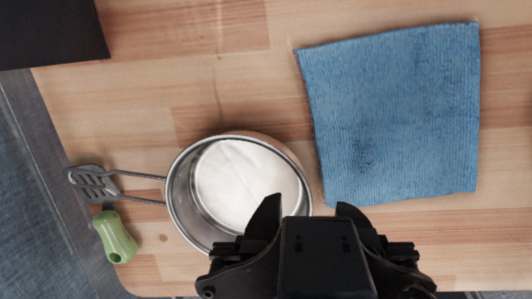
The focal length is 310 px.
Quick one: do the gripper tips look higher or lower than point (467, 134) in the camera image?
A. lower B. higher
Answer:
A
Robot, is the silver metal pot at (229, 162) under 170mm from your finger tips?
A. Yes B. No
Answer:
A
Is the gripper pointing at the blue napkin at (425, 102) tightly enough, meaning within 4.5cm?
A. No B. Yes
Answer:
A
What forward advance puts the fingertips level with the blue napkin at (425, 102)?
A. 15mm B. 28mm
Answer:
B
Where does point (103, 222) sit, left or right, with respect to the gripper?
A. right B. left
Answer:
B
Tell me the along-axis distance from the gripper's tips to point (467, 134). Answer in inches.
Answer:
1.0in.
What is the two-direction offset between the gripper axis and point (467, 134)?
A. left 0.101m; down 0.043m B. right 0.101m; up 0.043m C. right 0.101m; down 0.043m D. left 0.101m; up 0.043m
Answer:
B
